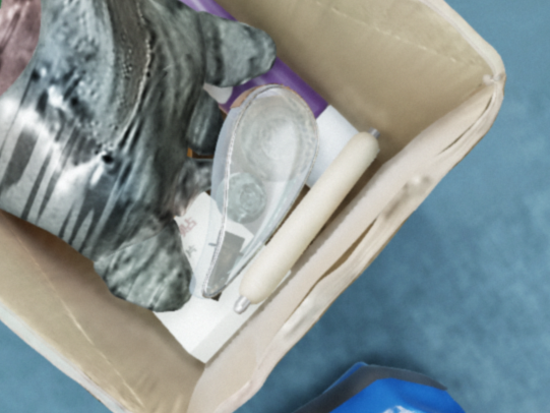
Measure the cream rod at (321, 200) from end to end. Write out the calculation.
True size ≈ 9.5 cm
Edge pixels: (235, 312), (377, 130)
Size in pixels = √((377 - 235)² + (312 - 130)²) = 231 px
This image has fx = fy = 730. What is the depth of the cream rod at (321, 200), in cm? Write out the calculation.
Distance from the camera = focal length · true size / size in pixels = 730 · 9.5 / 231 = 30.0 cm
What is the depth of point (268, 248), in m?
0.281
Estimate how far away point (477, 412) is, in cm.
34.2
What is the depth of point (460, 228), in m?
0.347
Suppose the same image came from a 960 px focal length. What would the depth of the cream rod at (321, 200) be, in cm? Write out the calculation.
Distance from the camera = focal length · true size / size in pixels = 960 · 9.5 / 231 = 39.5 cm
